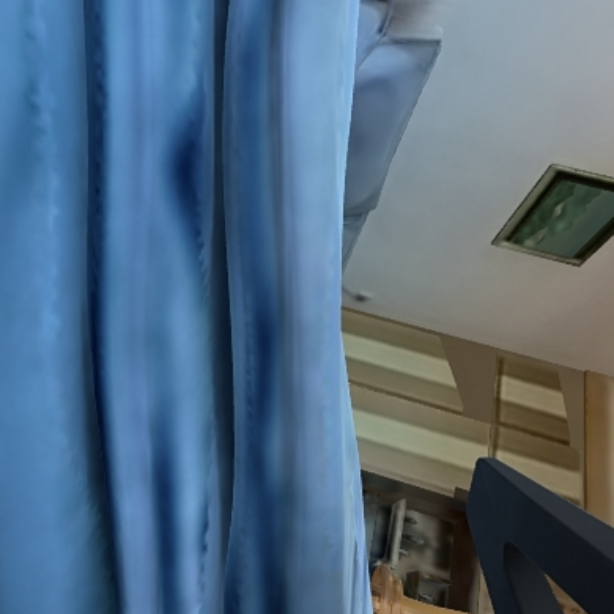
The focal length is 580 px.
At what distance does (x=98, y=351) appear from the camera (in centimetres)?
9.9

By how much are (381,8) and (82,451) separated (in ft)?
6.428

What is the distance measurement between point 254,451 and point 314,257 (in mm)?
40

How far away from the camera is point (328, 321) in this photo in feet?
0.351

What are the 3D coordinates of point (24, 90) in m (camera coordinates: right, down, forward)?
(-0.043, -0.032, 0.082)

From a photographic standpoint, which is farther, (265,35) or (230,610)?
(230,610)

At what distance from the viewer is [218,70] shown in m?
0.106

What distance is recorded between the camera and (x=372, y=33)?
5.810 ft

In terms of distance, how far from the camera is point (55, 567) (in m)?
0.103

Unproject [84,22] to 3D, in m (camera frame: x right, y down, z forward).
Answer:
(-0.037, -0.047, 0.092)

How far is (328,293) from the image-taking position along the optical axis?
0.347ft

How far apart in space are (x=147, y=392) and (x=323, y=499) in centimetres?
4.1

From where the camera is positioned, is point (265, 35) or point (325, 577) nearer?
point (265, 35)

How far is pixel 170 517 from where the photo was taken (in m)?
0.104

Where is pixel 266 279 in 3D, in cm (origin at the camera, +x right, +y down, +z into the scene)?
(-0.8, -0.5, 10.4)

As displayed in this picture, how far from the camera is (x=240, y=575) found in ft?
0.399

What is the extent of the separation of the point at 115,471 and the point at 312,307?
46 millimetres

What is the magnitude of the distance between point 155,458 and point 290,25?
7.7 cm

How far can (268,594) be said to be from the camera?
121 millimetres

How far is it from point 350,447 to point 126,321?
0.356ft
